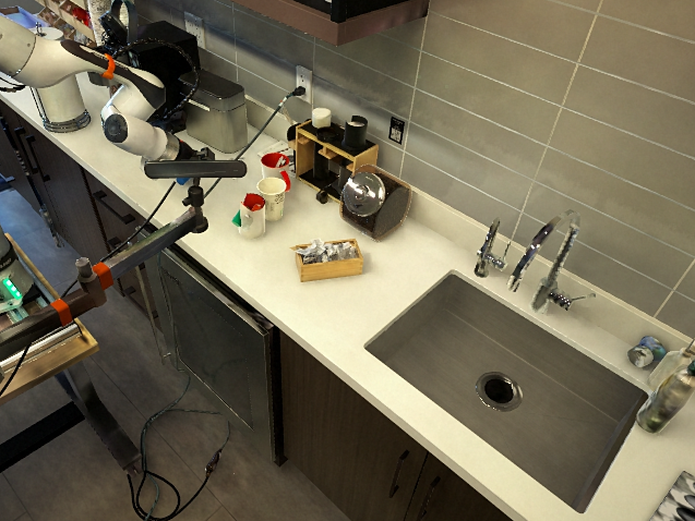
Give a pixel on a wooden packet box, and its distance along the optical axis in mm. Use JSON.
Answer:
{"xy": [335, 271], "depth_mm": 1465}

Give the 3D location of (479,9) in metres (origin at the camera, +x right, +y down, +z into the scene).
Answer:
(0.312, -0.594, 1.244)

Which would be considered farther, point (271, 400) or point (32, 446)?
point (32, 446)

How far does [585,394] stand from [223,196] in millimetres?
1239

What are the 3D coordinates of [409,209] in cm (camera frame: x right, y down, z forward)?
(20.0, -16.3, 169.2)

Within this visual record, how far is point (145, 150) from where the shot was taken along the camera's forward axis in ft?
4.326

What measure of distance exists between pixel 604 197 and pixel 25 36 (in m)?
1.340

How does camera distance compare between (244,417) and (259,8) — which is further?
(244,417)

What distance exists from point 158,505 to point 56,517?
1.094 feet

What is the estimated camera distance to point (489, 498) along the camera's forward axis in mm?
1087

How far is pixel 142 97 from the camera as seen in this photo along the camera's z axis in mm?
1301

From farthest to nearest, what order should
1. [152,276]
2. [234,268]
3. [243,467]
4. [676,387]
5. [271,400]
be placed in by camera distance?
[243,467] > [152,276] > [271,400] > [234,268] > [676,387]

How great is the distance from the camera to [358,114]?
167.4 cm

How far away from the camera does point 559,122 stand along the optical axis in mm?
1242

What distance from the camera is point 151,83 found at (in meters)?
1.300

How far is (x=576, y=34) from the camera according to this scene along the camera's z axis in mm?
1125

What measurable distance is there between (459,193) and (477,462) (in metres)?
0.762

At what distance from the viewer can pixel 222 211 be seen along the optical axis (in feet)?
5.461
